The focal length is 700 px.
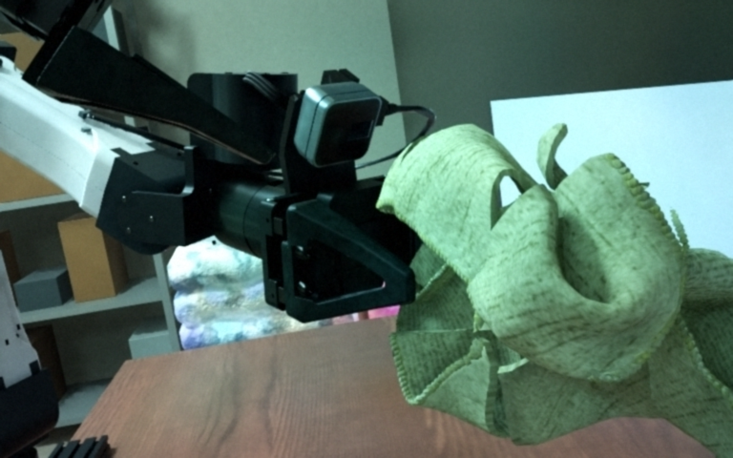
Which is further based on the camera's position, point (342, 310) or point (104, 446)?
point (104, 446)

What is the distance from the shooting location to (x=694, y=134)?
79.2 centimetres

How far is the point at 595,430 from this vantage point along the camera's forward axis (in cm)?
73.6

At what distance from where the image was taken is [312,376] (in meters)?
1.004

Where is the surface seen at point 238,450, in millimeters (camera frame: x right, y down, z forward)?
(-149, 258, 810)

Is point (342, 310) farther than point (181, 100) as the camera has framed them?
Yes

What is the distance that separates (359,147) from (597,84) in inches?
29.22

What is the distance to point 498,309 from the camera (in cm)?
25.9

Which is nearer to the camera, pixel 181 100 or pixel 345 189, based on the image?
pixel 181 100

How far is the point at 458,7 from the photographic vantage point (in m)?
1.771

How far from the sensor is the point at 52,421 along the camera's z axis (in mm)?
653

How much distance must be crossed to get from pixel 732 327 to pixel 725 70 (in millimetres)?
519

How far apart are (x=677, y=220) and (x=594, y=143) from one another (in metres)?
0.839

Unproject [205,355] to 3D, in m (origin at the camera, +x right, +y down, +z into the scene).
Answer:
(-0.269, 0.212, 1.166)

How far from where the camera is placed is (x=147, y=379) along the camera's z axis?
109.3cm

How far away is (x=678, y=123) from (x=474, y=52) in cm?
92.2

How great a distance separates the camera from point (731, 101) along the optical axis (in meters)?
0.715
